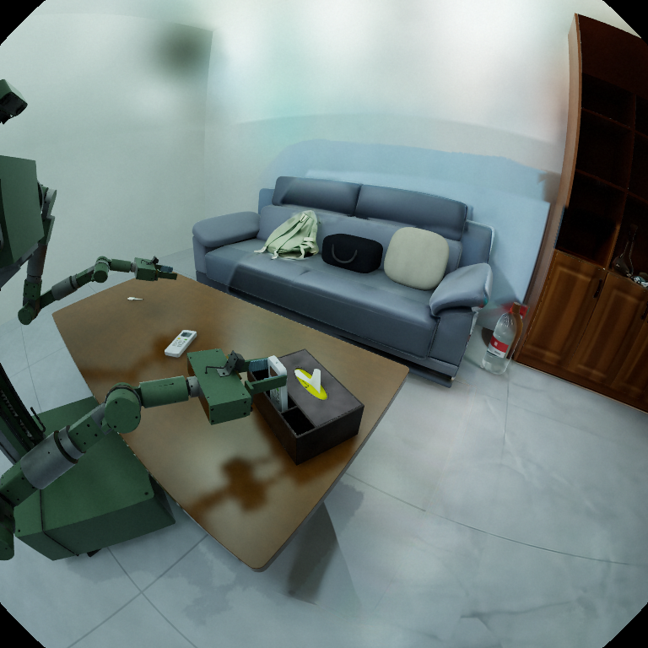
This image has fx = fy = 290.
Give an estimate of the distance between the clear water bottle located at [505, 338] and the pale green backpack located at [299, 229]. I need it in millimeters. Reply in plain English.
Answer:
Roughly 1471 mm.
Work out how far the pale green backpack located at [299, 229] is from the camera's viewpoint. I need it in millimeters. Reply in plain English.
Answer:
Estimated at 1928 mm.
i need the depth for the clear water bottle located at [505, 338]
I need it in millimeters. Reply in plain English.
Answer:
1423 mm or so.
What's the distance between the spot at pixel [137, 472] and the dark long-necked vessel located at [620, 262] (millimeters)? Reply in plain English.
Answer:
About 2462 mm apart.
Tell me the distance between the camera and the dark long-necked vessel located at [620, 262]. I need it in millimeters. Reply in plain English.
Answer:
Depth: 1086 mm.
Find the depth of the spot at pixel [242, 448]. I need it in millimeters. Reply in plain English.
Answer:
That's 576 mm.
Range to the white remote control located at [180, 339] (millimeters)? Reply in plain English.
Answer:
873 mm, roughly.
Quick one: depth of the dark tissue box organizer located at [331, 418] (millimeters)? Reply in plain English.
Answer:
The depth is 550 mm.
